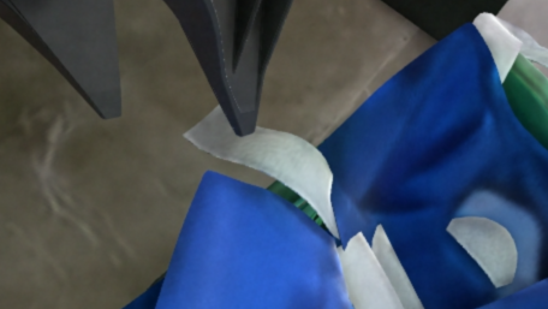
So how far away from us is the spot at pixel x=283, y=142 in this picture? 380 millimetres
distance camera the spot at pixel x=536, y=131 470 millimetres
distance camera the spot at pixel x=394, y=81 402 millimetres
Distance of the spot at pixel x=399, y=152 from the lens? 430 millimetres
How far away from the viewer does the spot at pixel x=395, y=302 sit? 422 millimetres
